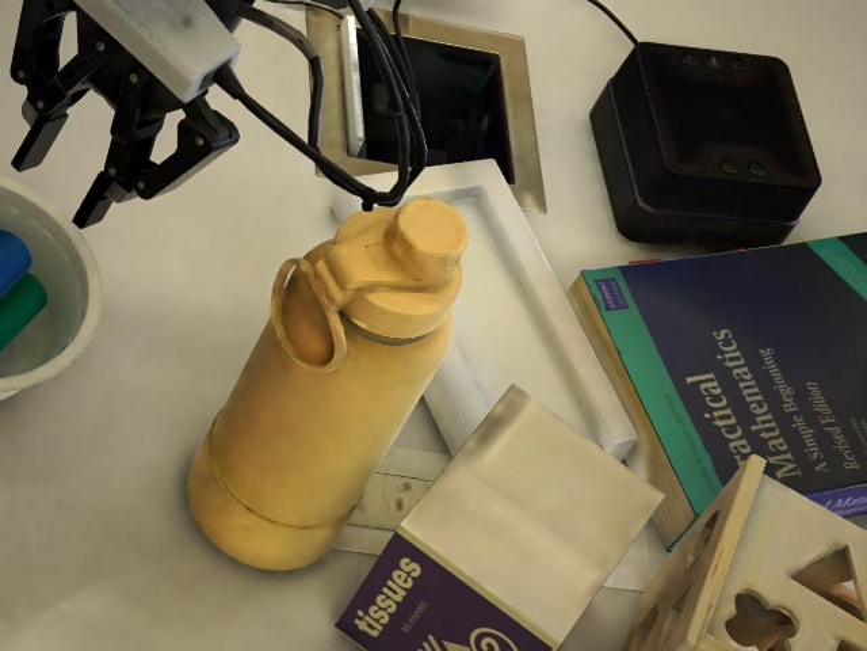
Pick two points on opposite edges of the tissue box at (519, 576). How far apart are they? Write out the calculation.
Actual span ≈ 10.6 cm
Edge pixels: (417, 501), (578, 619)
Span in the image = √((578 − 417)² + (619 − 501)²) = 200 px
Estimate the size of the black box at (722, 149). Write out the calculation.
Actual span ≈ 15.1 cm
Edge pixels: (593, 137), (816, 159)
Span in the image = √((816 − 593)² + (159 − 137)²) = 224 px
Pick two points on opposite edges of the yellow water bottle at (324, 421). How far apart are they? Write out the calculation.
Actual span ≈ 8.9 cm
Edge pixels: (241, 372), (384, 456)
Span in the image = √((384 − 241)² + (456 − 372)²) = 166 px
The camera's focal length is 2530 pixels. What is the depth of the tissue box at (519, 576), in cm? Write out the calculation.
Distance = focal length × actual span / span in the image = 2530 × 10.6 / 200 = 134.1 cm
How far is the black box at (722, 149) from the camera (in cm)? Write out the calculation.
Distance = focal length × actual span / span in the image = 2530 × 15.1 / 224 = 170.5 cm
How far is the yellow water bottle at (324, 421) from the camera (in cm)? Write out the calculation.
Distance = focal length × actual span / span in the image = 2530 × 8.9 / 166 = 135.6 cm
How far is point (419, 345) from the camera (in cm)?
129.0
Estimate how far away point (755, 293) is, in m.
1.626
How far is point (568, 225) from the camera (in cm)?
166.8
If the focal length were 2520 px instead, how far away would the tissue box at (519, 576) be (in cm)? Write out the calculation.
Distance = focal length × actual span / span in the image = 2520 × 10.6 / 200 = 133.6 cm
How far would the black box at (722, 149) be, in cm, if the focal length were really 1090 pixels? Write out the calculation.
Distance = focal length × actual span / span in the image = 1090 × 15.1 / 224 = 73.5 cm
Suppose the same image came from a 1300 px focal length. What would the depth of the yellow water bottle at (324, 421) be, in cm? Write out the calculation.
Distance = focal length × actual span / span in the image = 1300 × 8.9 / 166 = 69.7 cm
